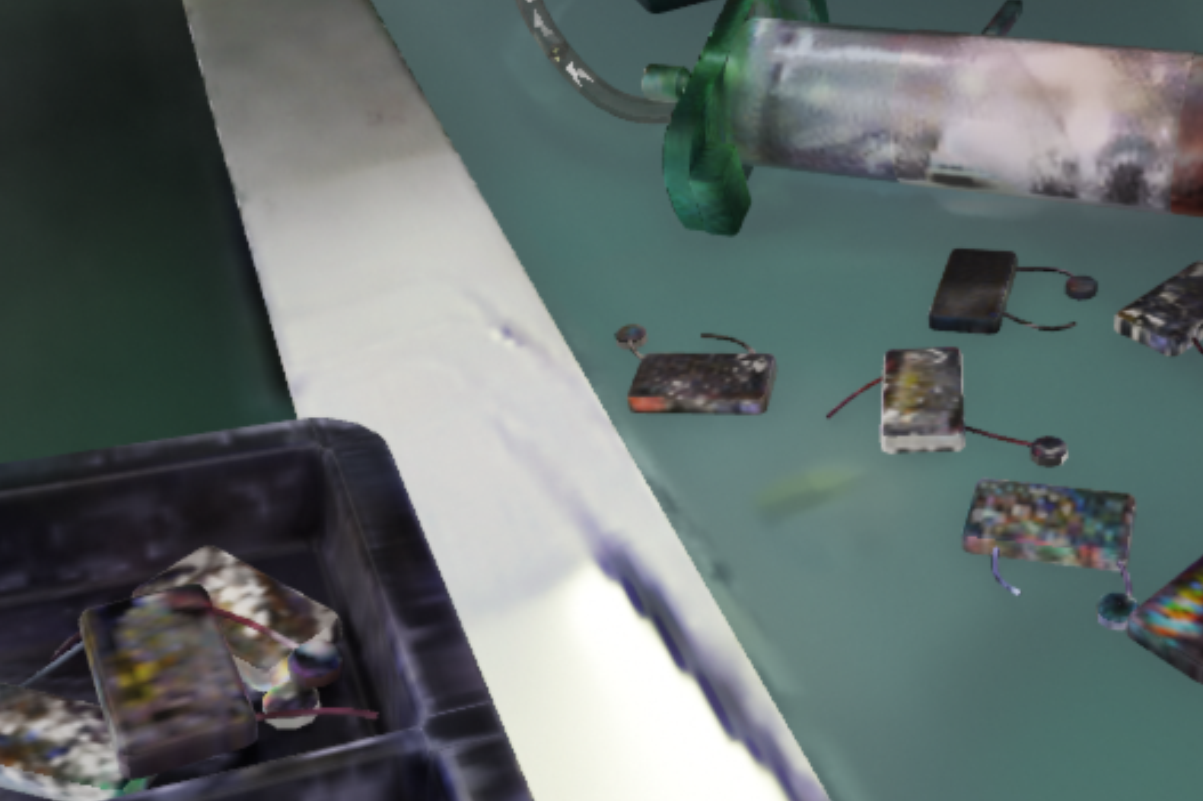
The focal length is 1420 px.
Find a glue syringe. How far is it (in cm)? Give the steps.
Pixel: (1074, 117)
Endpoints: (991, 193), (1005, 36)
Apparent size = √((1005 - 991)² + (193 - 36)²) = 158 px
Actual size ≈ 3.8 cm
Depth = focal length · actual size / apparent size = 1420 · 3.8 / 158 = 34.2 cm
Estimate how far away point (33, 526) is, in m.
0.207
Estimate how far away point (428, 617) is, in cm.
19.3
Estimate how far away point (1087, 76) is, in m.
0.338
